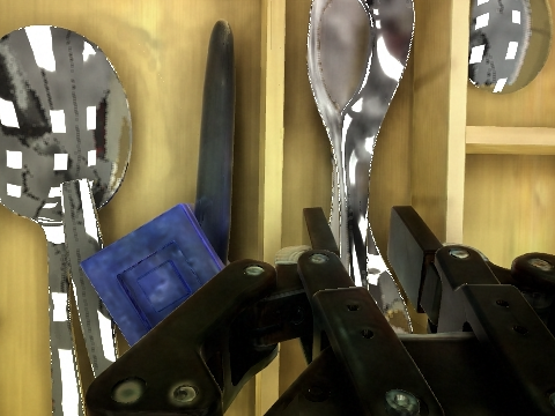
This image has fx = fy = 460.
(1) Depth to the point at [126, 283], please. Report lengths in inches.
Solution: approx. 5.8 inches
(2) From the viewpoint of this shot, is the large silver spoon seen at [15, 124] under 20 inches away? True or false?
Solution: true
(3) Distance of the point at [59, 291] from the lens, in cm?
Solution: approx. 17.3 centimeters
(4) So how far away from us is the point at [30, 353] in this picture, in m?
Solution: approx. 0.187 meters
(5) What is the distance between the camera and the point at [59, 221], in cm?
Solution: approx. 17.5 centimeters
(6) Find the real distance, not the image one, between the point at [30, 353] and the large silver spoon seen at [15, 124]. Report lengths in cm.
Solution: approx. 9.5 centimeters
